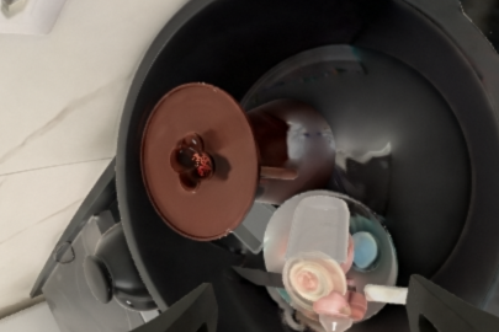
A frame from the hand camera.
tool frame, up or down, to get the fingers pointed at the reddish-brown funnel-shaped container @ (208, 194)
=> down
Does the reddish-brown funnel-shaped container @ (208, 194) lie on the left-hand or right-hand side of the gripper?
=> left
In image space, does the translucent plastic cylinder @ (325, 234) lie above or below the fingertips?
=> above
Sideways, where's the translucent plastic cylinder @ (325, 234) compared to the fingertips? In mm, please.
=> right by 22 millimeters
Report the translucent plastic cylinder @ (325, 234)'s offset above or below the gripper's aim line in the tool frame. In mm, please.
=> down by 82 millimeters
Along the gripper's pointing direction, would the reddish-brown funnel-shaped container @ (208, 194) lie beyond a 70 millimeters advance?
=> yes
